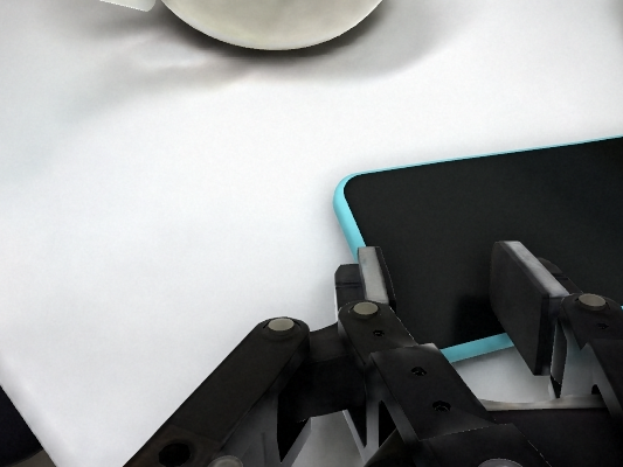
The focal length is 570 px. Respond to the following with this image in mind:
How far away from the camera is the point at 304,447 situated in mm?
151

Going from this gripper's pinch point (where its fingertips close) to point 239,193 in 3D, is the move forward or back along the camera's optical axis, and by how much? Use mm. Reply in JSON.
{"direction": "forward", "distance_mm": 27}

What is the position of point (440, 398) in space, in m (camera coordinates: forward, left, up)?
(0.087, -0.020, -0.025)

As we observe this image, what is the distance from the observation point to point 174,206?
0.190 m

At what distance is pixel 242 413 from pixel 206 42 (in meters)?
0.185

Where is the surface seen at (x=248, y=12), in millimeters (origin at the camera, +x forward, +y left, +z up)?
(203, 22, 79)

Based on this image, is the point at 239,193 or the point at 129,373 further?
the point at 239,193

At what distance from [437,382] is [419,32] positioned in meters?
0.208

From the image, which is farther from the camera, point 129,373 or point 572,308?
point 129,373

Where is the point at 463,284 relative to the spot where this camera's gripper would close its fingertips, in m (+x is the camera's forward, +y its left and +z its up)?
(0.005, -0.010, -0.003)

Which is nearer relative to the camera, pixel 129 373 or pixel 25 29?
pixel 129 373

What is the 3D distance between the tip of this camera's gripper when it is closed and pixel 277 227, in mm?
54

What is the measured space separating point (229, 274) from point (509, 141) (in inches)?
4.94

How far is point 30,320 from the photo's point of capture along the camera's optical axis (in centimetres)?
16.2

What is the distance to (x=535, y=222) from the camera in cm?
19.1

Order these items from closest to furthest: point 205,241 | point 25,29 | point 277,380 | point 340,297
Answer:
1. point 277,380
2. point 340,297
3. point 205,241
4. point 25,29

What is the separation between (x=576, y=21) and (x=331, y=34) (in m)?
0.137

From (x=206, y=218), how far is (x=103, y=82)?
0.076 meters

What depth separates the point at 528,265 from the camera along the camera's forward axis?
14.4cm

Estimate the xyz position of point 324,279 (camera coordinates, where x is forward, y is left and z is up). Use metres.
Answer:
(0.181, -0.004, -0.015)

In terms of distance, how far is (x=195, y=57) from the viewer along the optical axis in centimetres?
23.3

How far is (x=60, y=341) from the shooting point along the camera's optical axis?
0.159 metres

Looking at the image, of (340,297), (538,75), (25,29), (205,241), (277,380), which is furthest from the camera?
(538,75)

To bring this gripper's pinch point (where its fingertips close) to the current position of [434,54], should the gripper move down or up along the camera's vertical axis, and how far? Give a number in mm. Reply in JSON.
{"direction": "up", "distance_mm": 92}

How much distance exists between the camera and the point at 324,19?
213 mm

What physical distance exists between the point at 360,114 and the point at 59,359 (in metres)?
0.139

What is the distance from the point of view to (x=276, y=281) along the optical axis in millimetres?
178
